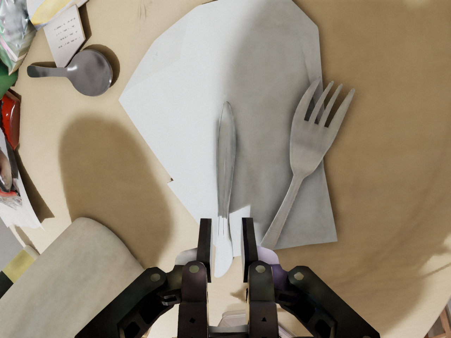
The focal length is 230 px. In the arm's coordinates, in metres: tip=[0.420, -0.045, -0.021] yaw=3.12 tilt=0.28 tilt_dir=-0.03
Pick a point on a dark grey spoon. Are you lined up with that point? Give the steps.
Dark grey spoon: at (88, 75)
Spot straight below the gripper: (233, 213)
Error right in the image ≈ -0.111 m
Error up in the image ≈ 0.100 m
Image right, in the arm's axes = (cos(yaw), sin(yaw)) = (cos(3.12), sin(3.12)) = (-1.000, 0.022)
Image up, in the arm's axes = (-sin(yaw), cos(yaw)) = (-0.022, -1.000)
Move = error right × image right + error up × image up = -0.111 × (-1.000, 0.022) + 0.100 × (-0.022, -1.000) = (0.109, -0.102) m
Target = tip + move = (0.420, -0.045) + (0.109, -0.102) = (0.529, -0.147) m
Length of the move = √(0.109² + (-0.102)²) = 0.149 m
Lined up (within 0.02 m)? 0.149 ≥ 0.02, so no
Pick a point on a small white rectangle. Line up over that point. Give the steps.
Small white rectangle: at (63, 43)
Spot straight below the gripper: (233, 213)
Error right in the image ≈ -0.131 m
Error up in the image ≈ 0.129 m
Image right, in the arm's axes = (cos(yaw), sin(yaw)) = (cos(3.12), sin(3.12)) = (-1.000, 0.022)
Image up, in the arm's axes = (-sin(yaw), cos(yaw)) = (-0.022, -1.000)
Move = error right × image right + error up × image up = -0.131 × (-1.000, 0.022) + 0.129 × (-0.022, -1.000) = (0.128, -0.132) m
Target = tip + move = (0.420, -0.045) + (0.128, -0.132) = (0.548, -0.177) m
Length of the move = √(0.128² + (-0.132)²) = 0.184 m
Lined up to begin with (within 0.02 m)? 0.184 ≥ 0.02, so no
